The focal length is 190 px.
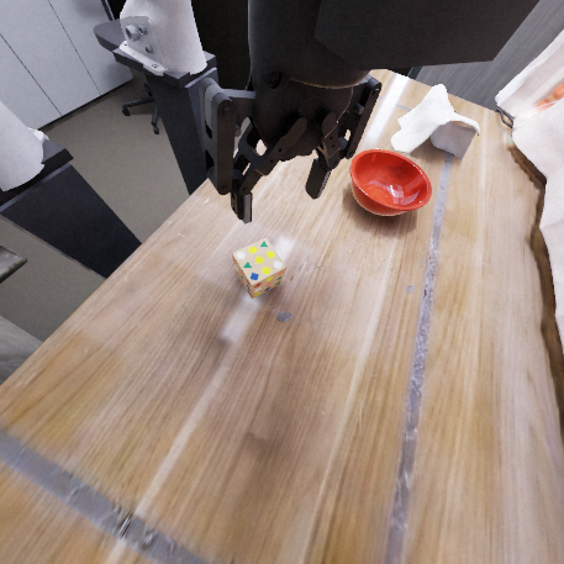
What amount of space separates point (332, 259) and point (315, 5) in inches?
11.52

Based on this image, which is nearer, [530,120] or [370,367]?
[370,367]

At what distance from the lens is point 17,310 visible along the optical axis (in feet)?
3.26

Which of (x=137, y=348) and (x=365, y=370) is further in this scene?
(x=365, y=370)

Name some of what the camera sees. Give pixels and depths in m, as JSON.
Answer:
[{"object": "beige patterned cube", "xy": [270, 272], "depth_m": 0.265}, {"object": "white napkin", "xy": [435, 116], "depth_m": 0.467}, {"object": "red bowl", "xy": [398, 194], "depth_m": 0.440}]

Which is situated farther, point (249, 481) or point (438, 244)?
point (438, 244)

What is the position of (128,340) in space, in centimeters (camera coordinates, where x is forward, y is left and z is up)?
(25.6, 20.9, -7.9)

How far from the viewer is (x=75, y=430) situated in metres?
0.21

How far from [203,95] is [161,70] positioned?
0.63 metres

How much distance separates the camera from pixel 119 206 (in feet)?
4.40

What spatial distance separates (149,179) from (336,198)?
5.450ft

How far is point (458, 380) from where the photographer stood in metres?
0.30

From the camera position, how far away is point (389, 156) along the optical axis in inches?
16.67

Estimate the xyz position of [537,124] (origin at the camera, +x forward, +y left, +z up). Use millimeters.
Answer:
(539, -666, 412)

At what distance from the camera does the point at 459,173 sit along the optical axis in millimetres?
519

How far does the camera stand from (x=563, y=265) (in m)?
0.37

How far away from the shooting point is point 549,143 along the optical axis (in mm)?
513

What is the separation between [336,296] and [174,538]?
0.34 meters
